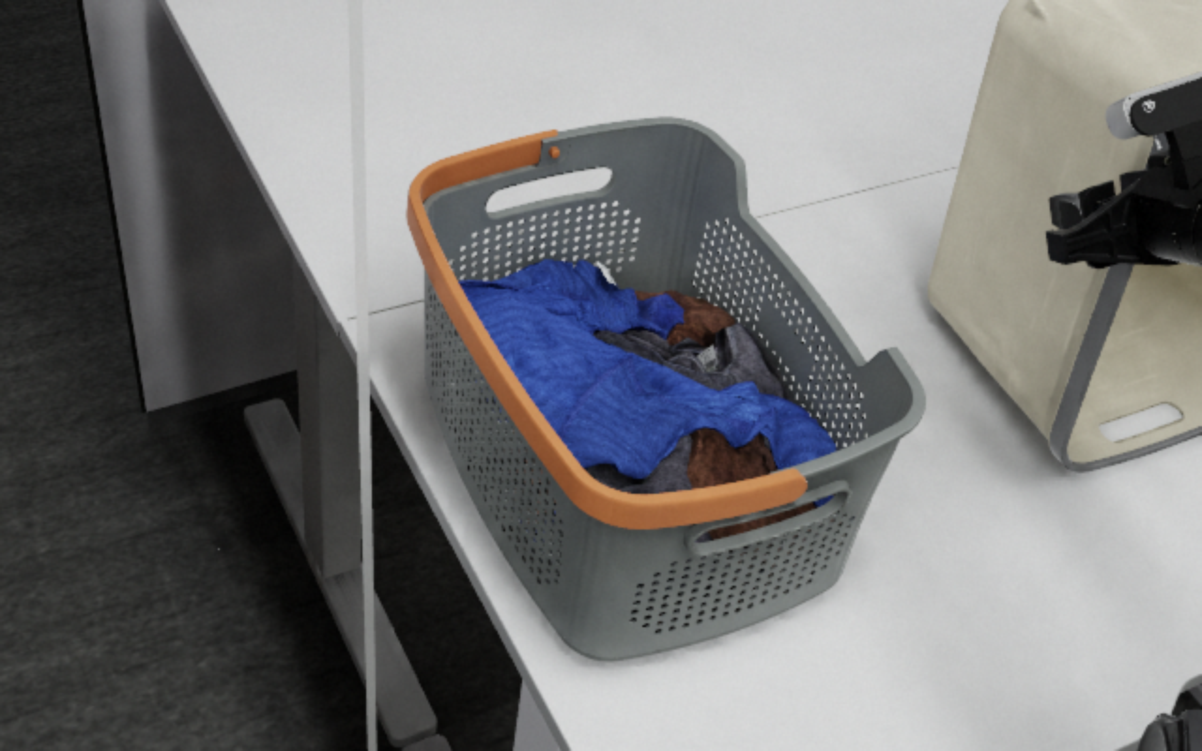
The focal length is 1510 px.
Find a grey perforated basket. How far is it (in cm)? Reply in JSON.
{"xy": [594, 566], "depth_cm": 97.6}
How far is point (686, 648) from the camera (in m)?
1.079
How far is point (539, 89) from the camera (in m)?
1.547
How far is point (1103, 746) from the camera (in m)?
1.060
